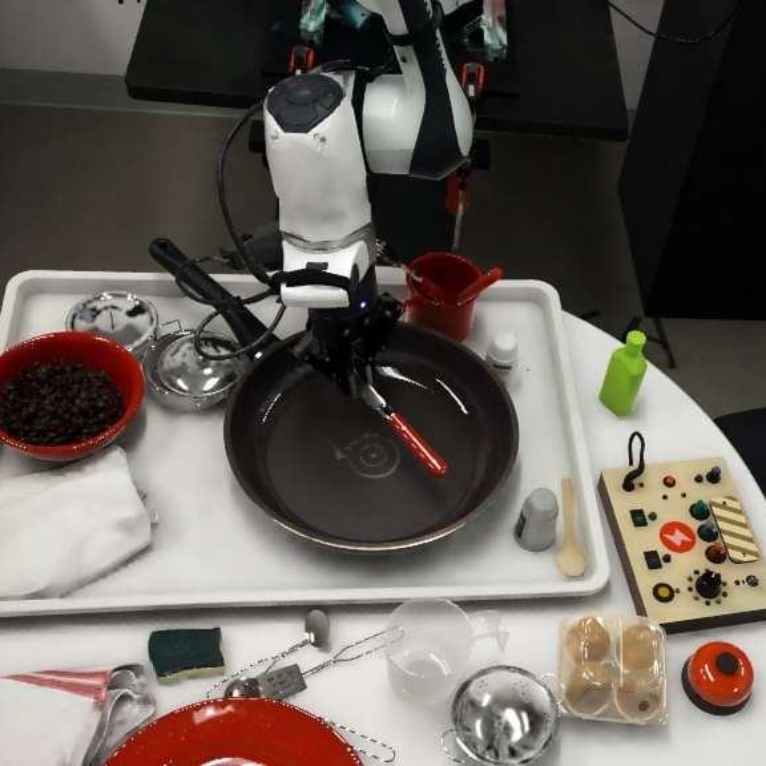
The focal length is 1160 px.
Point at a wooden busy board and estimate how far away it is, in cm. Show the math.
Position in the image: (714, 573)
Edges: (621, 565), (751, 524)
Span in the image = √((751 - 621)² + (565 - 524)²) = 136 px
Physical span ≈ 15.3 cm
Depth = focal length · physical span / span in the image = 1160 · 15.3 / 136 = 130.5 cm
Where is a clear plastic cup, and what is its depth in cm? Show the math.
Position in the image: (440, 640)
Edges: (388, 679), (471, 613)
Span in the image = √((471 - 388)² + (679 - 613)²) = 106 px
Physical span ≈ 10.0 cm
Depth = focal length · physical span / span in the image = 1160 · 10.0 / 106 = 109.4 cm
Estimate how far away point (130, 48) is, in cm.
261.5
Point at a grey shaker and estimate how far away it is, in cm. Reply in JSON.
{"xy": [544, 503], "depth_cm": 119.1}
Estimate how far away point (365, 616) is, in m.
1.163
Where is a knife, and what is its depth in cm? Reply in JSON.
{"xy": [435, 467], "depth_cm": 121.1}
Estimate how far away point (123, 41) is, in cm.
260.0
